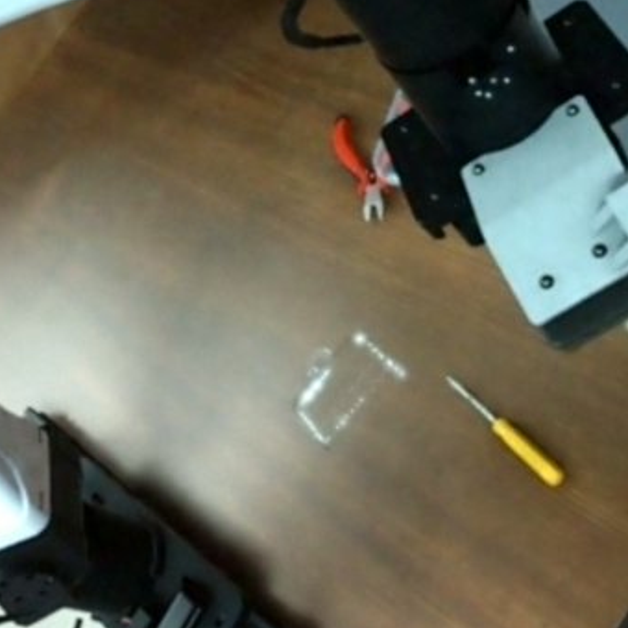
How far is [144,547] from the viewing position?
611mm

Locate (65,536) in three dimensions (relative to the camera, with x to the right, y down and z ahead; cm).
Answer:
(-13.0, 11.6, 51.6)

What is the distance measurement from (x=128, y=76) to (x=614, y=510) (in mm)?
658

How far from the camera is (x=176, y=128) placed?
2.827 ft

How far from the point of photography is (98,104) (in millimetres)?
949

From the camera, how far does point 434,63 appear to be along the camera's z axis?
1.004 feet

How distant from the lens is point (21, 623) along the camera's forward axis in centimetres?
56.4

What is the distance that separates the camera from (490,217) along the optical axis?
1.070 ft

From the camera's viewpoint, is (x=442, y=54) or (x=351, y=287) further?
(x=351, y=287)

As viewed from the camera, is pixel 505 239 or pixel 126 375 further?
pixel 126 375

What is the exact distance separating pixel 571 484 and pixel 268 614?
207mm

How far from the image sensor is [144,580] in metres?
0.608

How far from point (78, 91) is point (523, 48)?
2.475 feet

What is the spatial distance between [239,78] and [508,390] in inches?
16.60

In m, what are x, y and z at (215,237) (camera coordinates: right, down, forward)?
(-0.080, -0.064, 0.772)

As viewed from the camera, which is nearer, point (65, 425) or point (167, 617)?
point (167, 617)

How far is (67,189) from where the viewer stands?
91.7cm

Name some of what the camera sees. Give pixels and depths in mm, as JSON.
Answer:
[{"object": "red handled pliers", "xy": [350, 156], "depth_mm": 705}]
